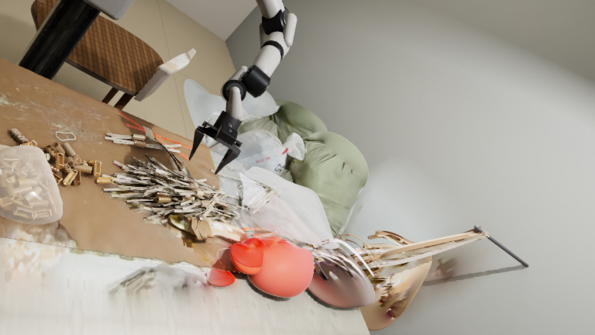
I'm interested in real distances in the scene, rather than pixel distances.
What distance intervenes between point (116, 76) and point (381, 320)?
1466 mm

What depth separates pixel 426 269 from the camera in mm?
1814

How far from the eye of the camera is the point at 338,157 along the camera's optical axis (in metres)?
2.528

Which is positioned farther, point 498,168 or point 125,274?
point 498,168

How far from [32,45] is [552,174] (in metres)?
2.179

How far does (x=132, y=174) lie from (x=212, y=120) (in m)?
1.882

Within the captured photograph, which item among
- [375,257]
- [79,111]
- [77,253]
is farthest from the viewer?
[375,257]

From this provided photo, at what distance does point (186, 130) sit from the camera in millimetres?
2752

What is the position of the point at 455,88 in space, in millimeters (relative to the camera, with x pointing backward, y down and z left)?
(-2495, -454, -915)

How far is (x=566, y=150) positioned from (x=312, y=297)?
148.7 cm

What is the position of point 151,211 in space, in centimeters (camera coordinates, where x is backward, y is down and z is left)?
(-101.9, 10.3, 34.4)

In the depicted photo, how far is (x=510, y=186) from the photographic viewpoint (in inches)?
83.95

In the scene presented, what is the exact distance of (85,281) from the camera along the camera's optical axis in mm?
785

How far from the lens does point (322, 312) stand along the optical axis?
129.0 centimetres

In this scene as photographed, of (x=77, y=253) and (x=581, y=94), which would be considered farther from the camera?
(x=581, y=94)

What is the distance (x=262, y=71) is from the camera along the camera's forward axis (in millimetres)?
1064

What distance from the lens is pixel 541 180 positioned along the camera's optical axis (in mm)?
2048

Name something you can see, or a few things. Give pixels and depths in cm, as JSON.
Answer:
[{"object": "chair", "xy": [113, 44], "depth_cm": 189.0}, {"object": "red plastic bag", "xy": [263, 262], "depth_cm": 112.0}]
